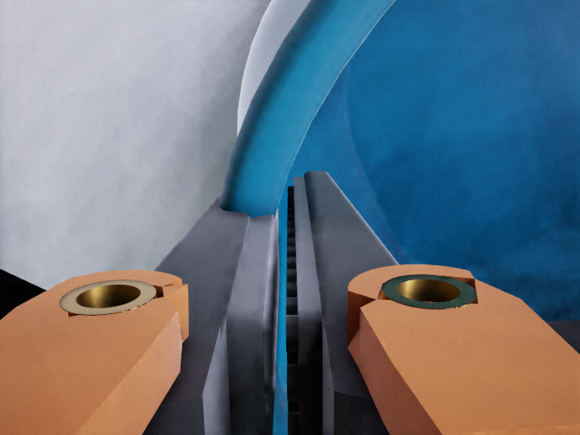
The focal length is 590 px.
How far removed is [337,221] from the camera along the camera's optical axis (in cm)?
7.3

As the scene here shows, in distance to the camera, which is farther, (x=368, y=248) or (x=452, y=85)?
(x=452, y=85)

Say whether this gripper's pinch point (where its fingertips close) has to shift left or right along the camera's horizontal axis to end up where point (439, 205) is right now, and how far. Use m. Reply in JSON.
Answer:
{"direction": "right", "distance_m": 0.059}

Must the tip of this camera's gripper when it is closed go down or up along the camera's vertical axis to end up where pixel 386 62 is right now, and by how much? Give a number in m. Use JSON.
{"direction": "up", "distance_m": 0.051}

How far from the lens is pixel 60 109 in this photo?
17.7cm

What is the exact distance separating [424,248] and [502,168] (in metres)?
0.04

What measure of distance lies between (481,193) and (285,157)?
0.559 ft

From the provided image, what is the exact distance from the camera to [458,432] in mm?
23

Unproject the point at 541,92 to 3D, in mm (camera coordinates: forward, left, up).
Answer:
(208, -89, 44)

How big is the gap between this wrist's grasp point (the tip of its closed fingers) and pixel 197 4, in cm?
9.3

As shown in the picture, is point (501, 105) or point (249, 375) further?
point (501, 105)

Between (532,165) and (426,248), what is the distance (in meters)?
0.05

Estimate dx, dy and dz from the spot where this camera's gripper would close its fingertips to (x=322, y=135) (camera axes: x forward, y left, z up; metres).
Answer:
(0.076, -0.012, 0.028)

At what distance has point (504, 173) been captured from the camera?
22.6 centimetres

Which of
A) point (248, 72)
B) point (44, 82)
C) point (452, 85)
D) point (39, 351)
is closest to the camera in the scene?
point (39, 351)

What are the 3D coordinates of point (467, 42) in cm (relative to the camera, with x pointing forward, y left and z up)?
(18.7, -5.6, 5.6)

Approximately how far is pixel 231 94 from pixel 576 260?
6.69 inches

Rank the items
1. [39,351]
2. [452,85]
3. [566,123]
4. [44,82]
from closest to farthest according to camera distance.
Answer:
[39,351]
[44,82]
[452,85]
[566,123]

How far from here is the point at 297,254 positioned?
0.06 meters

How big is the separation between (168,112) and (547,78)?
13.1cm

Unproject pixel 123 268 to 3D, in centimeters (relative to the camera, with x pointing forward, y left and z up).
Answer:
(21.8, 6.2, -1.9)

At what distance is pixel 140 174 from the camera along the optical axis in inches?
7.78

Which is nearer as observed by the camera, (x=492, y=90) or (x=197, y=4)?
(x=197, y=4)

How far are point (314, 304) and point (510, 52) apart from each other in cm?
17.2

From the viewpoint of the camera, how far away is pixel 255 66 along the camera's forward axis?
0.12 metres

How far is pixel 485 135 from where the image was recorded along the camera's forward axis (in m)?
0.21

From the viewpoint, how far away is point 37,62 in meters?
0.17
